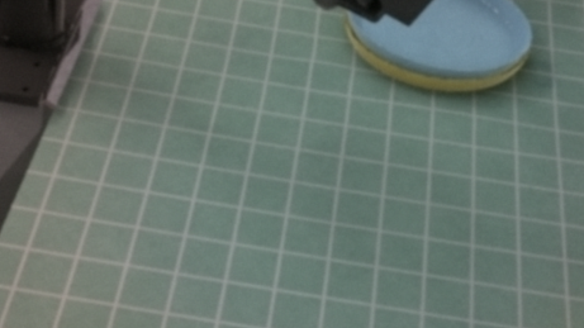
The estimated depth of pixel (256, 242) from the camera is 1.37 m.
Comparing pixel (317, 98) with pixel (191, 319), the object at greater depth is pixel (317, 98).
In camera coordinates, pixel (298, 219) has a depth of 1.40 m.
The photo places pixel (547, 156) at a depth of 1.52 m.
